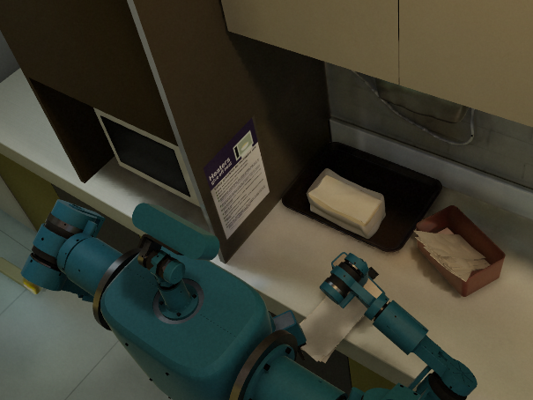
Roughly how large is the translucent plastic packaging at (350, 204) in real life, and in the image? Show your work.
Actual size ≈ 23.5 cm
Opposite edges: (311, 186), (382, 220)
Size in pixels = √((382 − 311)² + (220 − 186)²) = 79 px
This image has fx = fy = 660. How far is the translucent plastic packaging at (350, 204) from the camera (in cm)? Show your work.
Depth = focal length × actual size ÷ size in pixels = 660 × 23.5 ÷ 79 = 196.3 cm
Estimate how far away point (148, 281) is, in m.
1.176
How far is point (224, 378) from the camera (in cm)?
106.3
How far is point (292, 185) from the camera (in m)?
2.040
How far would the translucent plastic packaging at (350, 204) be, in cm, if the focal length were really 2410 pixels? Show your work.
Depth = focal length × actual size ÷ size in pixels = 2410 × 23.5 ÷ 79 = 716.9 cm
